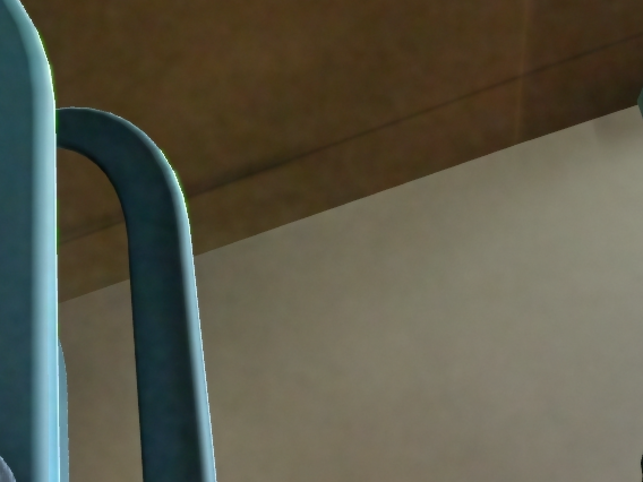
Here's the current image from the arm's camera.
### Estimate the depth separation of the spot at (x=336, y=259) relative to the spot at (x=466, y=15). (in millimeters) Format: JSON
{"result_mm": 173}

### Between the spot at (x=316, y=211) and the spot at (x=106, y=217), what's closest to the camera? Format: JSON
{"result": "spot at (x=106, y=217)"}

### Quick one: depth of the spot at (x=395, y=414), in millimeters? Format: JSON
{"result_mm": 488}

### Tell me the distance from the camera to the spot at (x=239, y=190). (in millimeters) Format: JSON
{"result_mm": 471}

### Between the spot at (x=239, y=190) and the spot at (x=395, y=414), how far is it, in millimeters? Format: JSON
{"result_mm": 216}

### How far are the spot at (x=466, y=15) and the spot at (x=106, y=217) from each other, in millimeters? Format: JSON
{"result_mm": 288}

### Can you tell how far the spot at (x=473, y=140) is from the camera, in millimeters? Format: JSON
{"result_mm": 490}

